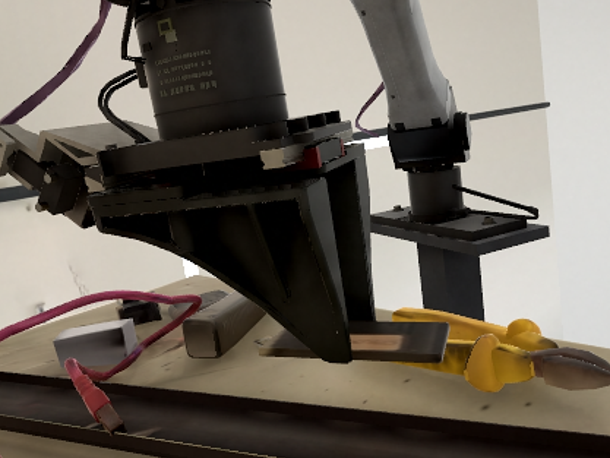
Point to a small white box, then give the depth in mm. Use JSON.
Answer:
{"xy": [111, 350], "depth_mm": 384}

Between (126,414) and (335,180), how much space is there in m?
0.175

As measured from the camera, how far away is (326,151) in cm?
21.8

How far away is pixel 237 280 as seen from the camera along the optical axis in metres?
0.229

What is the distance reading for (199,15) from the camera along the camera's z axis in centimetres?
20.5

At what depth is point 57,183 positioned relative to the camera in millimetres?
257

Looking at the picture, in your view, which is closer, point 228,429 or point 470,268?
point 228,429

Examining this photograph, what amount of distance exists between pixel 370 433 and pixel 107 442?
131 mm

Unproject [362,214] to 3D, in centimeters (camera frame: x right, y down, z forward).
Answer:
(2.6, -0.7, 24.9)

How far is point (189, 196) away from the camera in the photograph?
8.50 inches

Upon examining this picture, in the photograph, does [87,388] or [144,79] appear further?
[87,388]

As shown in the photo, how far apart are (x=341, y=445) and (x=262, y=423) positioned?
4.7 cm

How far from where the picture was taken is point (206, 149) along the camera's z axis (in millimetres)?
205

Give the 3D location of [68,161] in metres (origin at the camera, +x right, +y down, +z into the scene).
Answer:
(-0.116, -0.033, 0.268)

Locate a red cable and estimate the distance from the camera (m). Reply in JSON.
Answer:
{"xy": [84, 378], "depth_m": 0.287}

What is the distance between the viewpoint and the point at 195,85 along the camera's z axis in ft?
0.691

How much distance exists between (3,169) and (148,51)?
10.5 cm

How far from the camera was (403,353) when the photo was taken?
0.219 m

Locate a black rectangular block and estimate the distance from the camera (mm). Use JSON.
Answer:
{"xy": [401, 341], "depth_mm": 230}

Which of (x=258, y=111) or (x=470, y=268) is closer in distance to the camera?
(x=258, y=111)

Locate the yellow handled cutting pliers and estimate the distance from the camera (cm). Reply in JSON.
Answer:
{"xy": [489, 344], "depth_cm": 27.4}
